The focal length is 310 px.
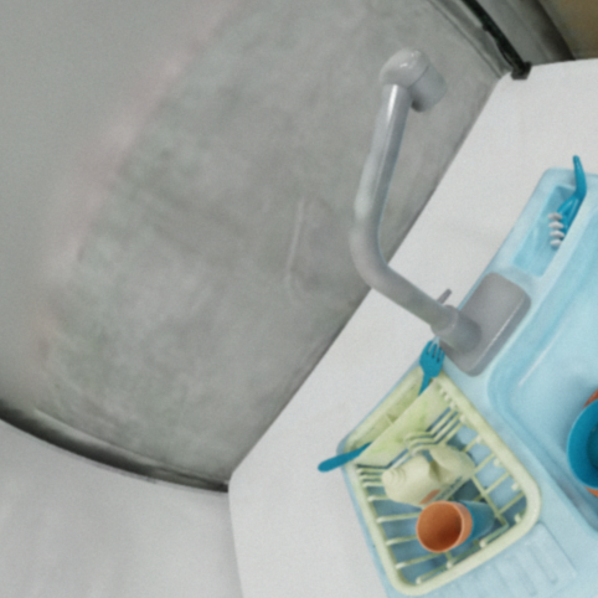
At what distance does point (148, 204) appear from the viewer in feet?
1.396

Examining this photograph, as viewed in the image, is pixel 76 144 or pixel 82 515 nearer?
pixel 76 144

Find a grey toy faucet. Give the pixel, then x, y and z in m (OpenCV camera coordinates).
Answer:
[480,320], at (0.147, 0.019, 0.222)

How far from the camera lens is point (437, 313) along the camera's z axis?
0.641 ft

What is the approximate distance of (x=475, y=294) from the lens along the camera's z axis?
236 mm

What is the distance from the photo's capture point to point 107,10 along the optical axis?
26.7cm

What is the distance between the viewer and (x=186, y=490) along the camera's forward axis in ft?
2.033

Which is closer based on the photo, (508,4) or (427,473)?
(427,473)

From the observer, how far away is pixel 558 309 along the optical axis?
202 mm

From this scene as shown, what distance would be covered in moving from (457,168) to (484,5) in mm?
587

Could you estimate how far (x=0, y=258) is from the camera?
382 millimetres

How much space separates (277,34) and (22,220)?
0.524 metres

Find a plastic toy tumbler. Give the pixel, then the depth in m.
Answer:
[436, 536], 0.175 m

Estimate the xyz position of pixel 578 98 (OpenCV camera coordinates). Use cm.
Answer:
(43.2, -30.3, 26.2)

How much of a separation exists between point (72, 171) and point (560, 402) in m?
0.673

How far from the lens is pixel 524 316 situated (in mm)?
199

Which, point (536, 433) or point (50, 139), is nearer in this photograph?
point (536, 433)

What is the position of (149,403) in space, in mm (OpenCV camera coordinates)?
(-312, 221, 573)

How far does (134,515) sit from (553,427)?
720 millimetres

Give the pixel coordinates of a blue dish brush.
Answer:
(560,216)
